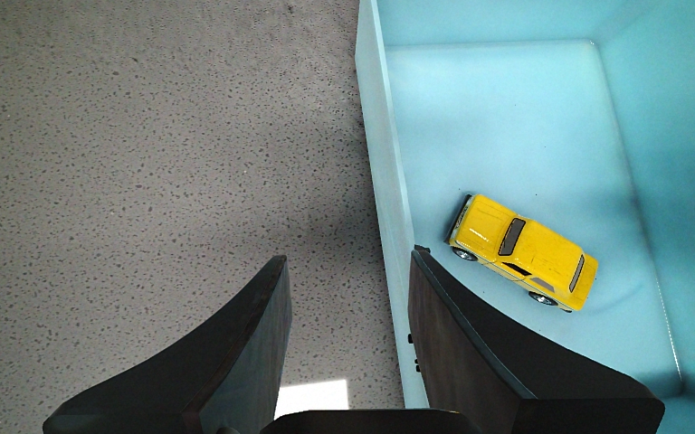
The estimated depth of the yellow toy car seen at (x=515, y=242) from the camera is 9 in.
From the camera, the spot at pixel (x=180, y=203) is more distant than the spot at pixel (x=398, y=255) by 2 in.
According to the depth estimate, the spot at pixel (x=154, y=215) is 10 in from the camera.
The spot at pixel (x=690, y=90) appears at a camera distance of 10 in.
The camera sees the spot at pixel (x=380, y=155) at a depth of 9 in.
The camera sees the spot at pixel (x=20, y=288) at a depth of 9 in.
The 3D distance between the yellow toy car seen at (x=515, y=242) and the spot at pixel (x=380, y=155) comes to 4 in.
